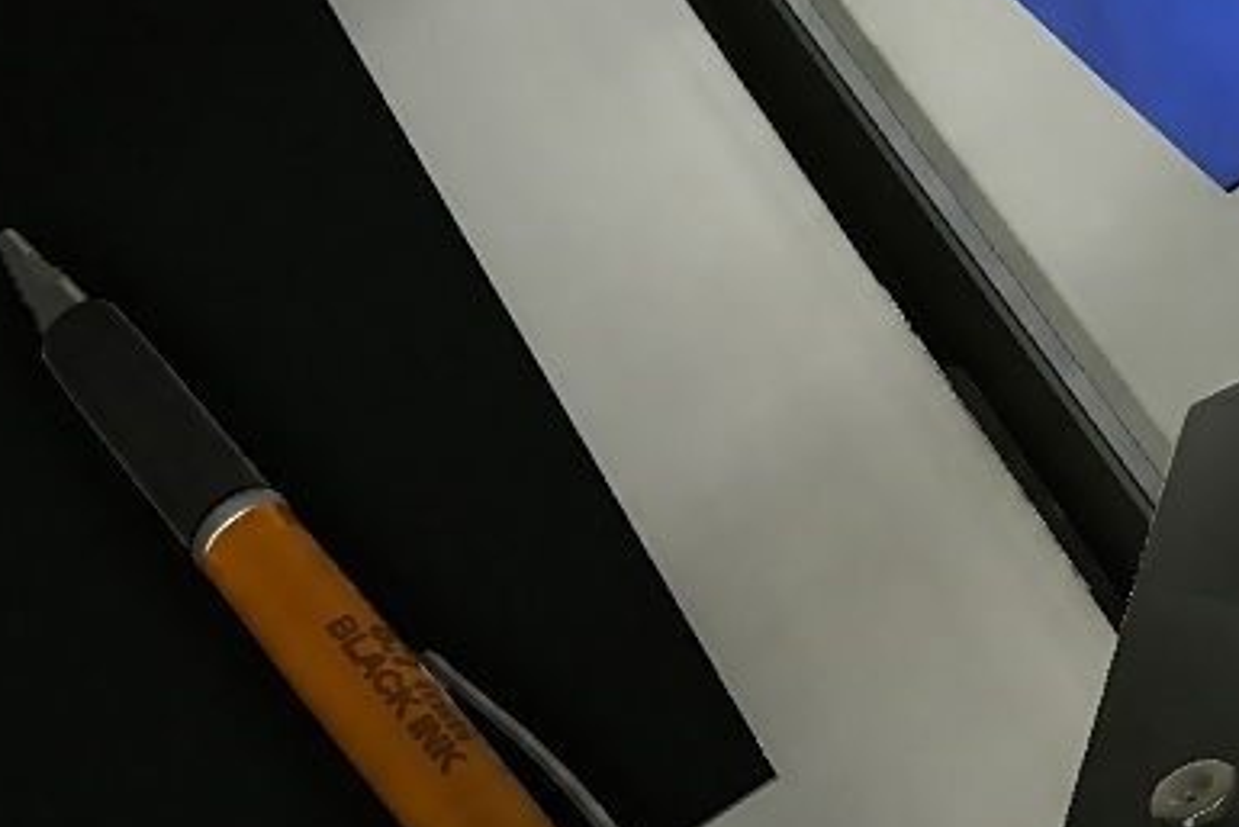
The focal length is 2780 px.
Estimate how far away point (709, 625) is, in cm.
30.7
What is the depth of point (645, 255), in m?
0.331
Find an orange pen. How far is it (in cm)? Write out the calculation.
Location: (194, 484)
Edge pixels: (238, 615), (323, 547)
Apparent size = √((323 − 238)² + (615 − 547)²) = 109 px
True size ≈ 1.2 cm
Depth = focal length × true size / apparent size = 2780 × 1.2 / 109 = 30.6 cm
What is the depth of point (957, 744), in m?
0.294
